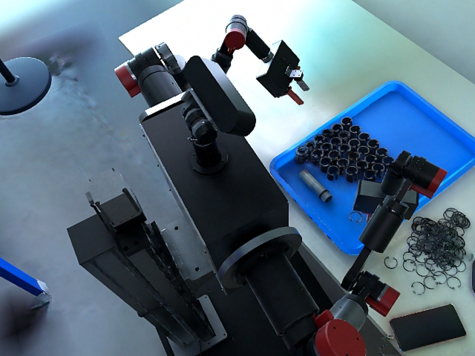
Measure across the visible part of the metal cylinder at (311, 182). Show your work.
Actual size ~ 12.6 cm
Opposite edges: (300, 171), (329, 200)
Size in the image = sqrt((329 - 300)**2 + (200 - 171)**2) = 41 px
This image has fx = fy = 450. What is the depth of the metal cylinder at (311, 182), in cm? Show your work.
Depth = focal length * actual size / size in the image = 450 * 12.6 / 41 = 138.3 cm
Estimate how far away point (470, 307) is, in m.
1.137
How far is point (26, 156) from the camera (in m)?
2.429
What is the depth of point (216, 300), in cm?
162.8
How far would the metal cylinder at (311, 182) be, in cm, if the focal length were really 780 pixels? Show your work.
Depth = focal length * actual size / size in the image = 780 * 12.6 / 41 = 239.7 cm
